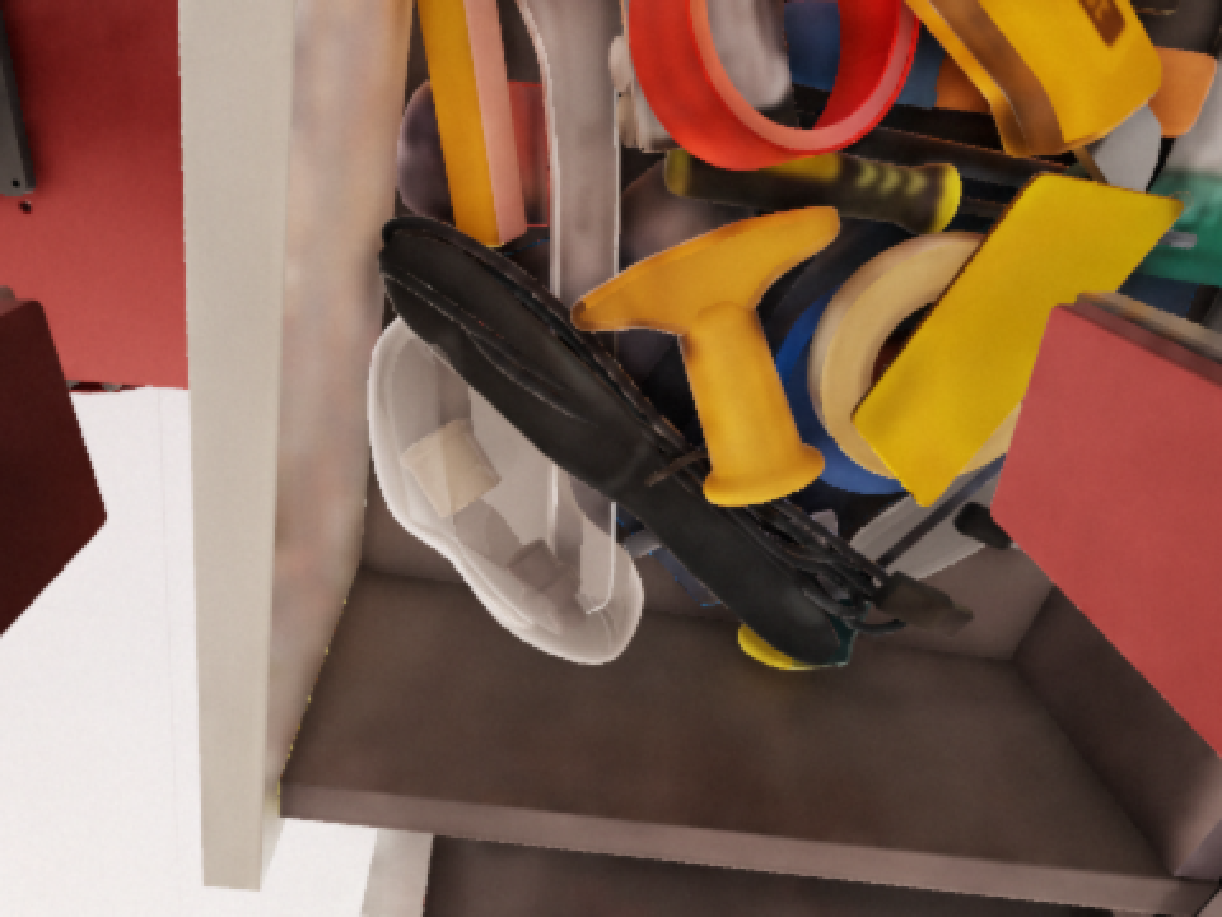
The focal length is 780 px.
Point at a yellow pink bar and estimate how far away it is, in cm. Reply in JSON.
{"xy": [484, 100], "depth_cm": 21.1}
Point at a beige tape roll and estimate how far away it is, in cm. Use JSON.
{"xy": [861, 319], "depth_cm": 21.4}
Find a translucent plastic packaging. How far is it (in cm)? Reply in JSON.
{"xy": [467, 482], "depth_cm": 24.3}
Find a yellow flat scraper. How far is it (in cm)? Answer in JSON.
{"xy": [935, 403], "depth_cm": 22.4}
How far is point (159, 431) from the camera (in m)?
1.192
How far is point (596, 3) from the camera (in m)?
0.203
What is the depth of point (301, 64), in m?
0.131
